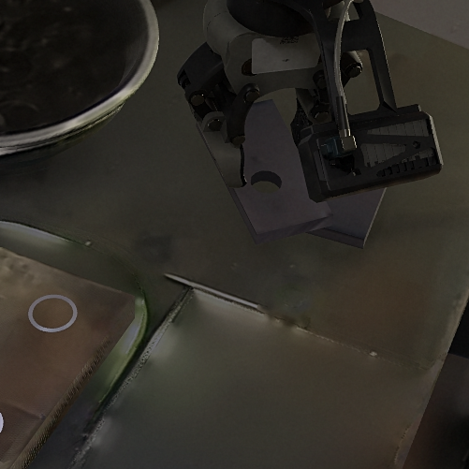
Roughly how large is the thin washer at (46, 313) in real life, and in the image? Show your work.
True span ≈ 2.6 cm
Edge pixels: (28, 313), (76, 313)
Apparent span = 76 - 28 = 48 px
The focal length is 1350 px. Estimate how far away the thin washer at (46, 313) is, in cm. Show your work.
Distance from the camera = focal length * true span / apparent span = 1350 * 2.6 / 48 = 73.1 cm
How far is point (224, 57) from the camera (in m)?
0.715
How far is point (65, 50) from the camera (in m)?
0.849
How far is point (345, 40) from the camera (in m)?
0.675
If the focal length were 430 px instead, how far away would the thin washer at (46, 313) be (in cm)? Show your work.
Distance from the camera = focal length * true span / apparent span = 430 * 2.6 / 48 = 23.3 cm
